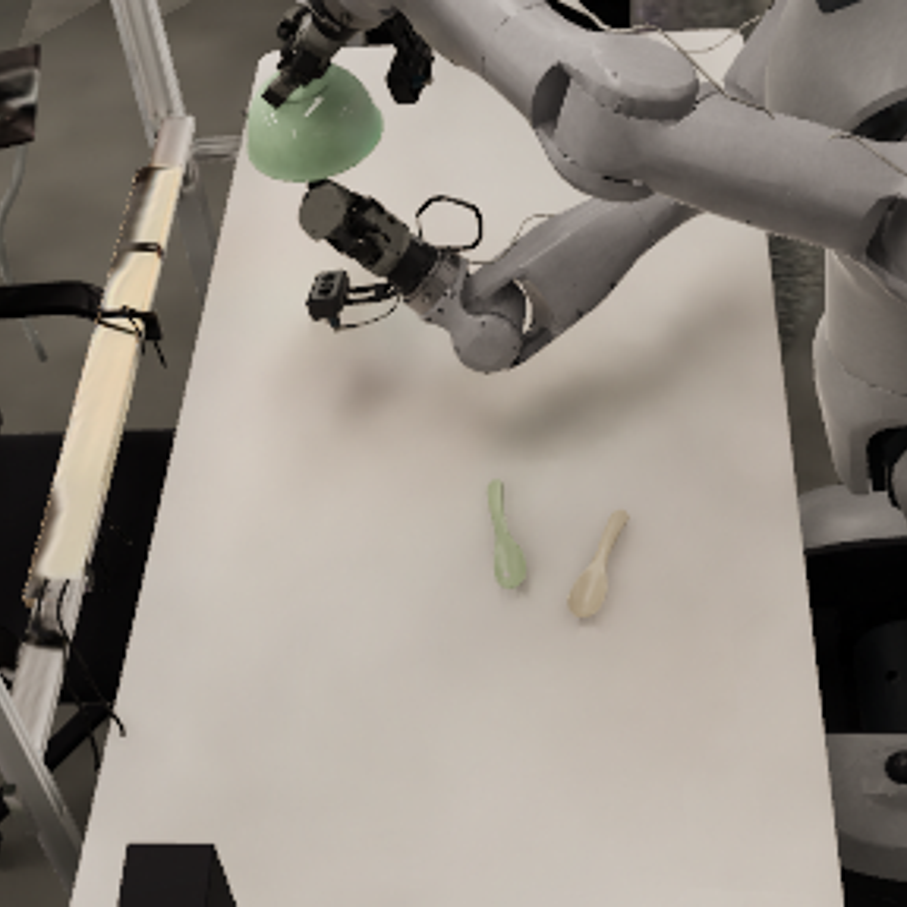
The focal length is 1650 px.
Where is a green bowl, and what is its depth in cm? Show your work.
Position in the image: (307, 149)
Opposite edges: (249, 135), (380, 113)
Size in the image = sqrt((380 - 249)**2 + (135 - 113)**2) = 133 px
Physical size ~ 14.2 cm
Depth = focal length * physical size / size in the image = 1650 * 14.2 / 133 = 176.2 cm
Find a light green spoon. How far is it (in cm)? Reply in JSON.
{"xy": [508, 562], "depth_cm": 180.4}
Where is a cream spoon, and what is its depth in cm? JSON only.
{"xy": [590, 577], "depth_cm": 177.0}
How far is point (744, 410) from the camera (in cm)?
190.8
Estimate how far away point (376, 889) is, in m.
1.571
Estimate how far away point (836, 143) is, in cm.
129.5
